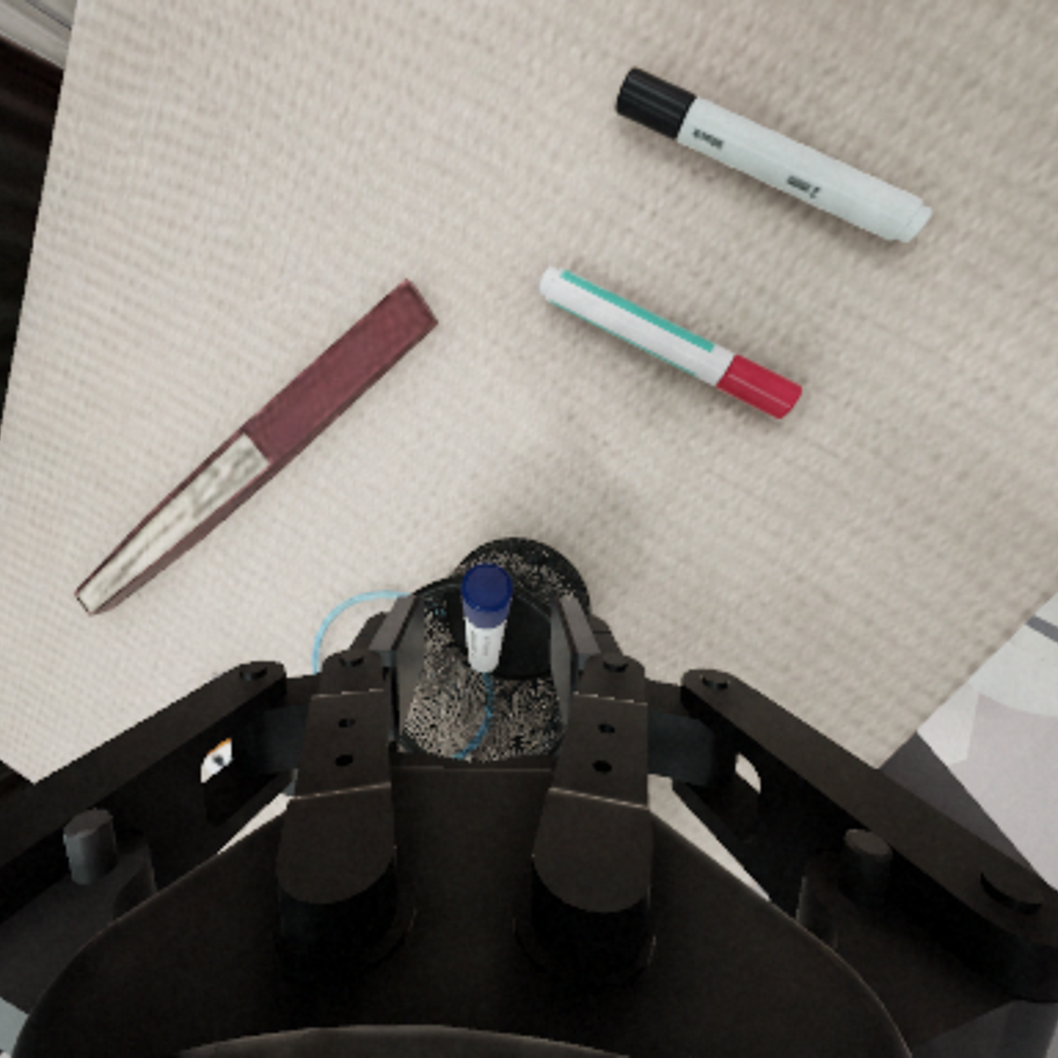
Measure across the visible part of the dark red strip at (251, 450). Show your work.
Real size ≈ 3.6 cm
Edges: (234, 431), (275, 476)
Size in pixels = √((275 − 234)² + (476 − 431)²) = 61 px
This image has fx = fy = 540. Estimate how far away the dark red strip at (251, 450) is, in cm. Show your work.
Distance = focal length × real size / size in pixels = 540 × 3.6 / 61 = 31.9 cm
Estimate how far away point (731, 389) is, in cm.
25.5
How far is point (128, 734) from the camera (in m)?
0.088
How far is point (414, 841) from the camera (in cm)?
6.8
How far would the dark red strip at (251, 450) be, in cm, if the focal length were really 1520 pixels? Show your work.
Distance = focal length × real size / size in pixels = 1520 × 3.6 / 61 = 89.7 cm
